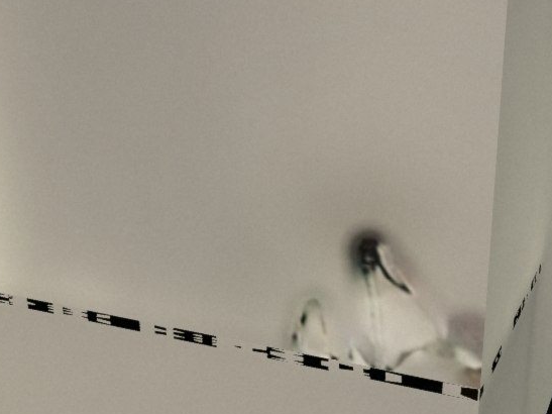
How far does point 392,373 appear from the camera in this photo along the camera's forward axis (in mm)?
1911

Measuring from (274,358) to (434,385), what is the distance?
363 mm

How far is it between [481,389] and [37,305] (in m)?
1.11

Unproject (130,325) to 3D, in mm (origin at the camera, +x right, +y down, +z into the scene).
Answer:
(-347, 283, 2175)

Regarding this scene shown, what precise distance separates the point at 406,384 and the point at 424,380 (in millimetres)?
42

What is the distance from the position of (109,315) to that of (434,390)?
0.80 meters

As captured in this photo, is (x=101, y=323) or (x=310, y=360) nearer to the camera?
(x=310, y=360)

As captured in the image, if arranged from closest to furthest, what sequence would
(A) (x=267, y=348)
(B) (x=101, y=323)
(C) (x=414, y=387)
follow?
(C) (x=414, y=387)
(A) (x=267, y=348)
(B) (x=101, y=323)

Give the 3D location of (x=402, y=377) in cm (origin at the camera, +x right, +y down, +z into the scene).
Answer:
(26.4, 35.6, 190.4)

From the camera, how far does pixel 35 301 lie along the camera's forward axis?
2.28 metres

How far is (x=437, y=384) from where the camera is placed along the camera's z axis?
1.87 m

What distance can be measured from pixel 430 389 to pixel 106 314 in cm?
80.1

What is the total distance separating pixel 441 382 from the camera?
186.8cm

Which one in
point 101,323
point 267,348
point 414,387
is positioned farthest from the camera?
point 101,323

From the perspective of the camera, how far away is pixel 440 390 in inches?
73.81

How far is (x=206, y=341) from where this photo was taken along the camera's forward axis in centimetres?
209.4

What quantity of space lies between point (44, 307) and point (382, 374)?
88.3 cm

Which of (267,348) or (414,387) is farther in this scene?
(267,348)

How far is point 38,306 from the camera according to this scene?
228.3 centimetres

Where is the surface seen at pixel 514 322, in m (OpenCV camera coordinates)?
(0.560, 0.272, 2.143)

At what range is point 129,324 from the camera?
2.17m

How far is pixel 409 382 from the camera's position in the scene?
6.234 feet
